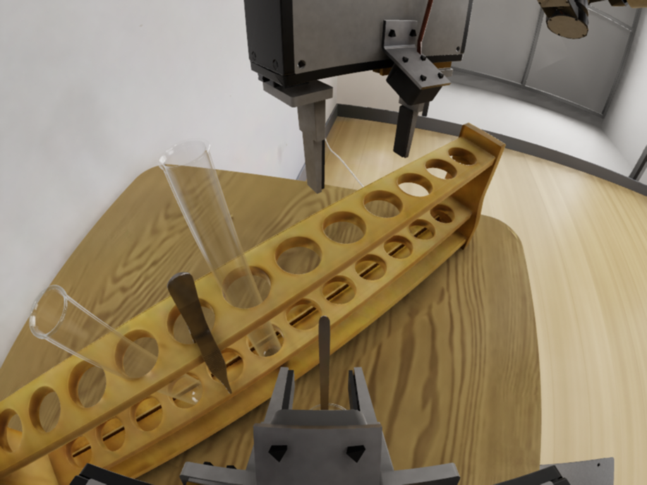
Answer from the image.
Before grasping point <256, 51>, should you move the gripper right? Answer: no
Point <63, 236> is on the left or the right of the end effector? Answer: left
How far must the fingertips go to be at the metal spatula at <323, 338>? Answer in millimeters. Number only. Answer: 28
Do I correct left or right to get aligned with point <425, 426>? Answer: right
Would moving the gripper 88mm in its pointing direction leave it still before point <425, 426>? Answer: no
Tell me the distance from the viewpoint to point <256, 51>. Answer in millimeters. Number only. Answer: 149
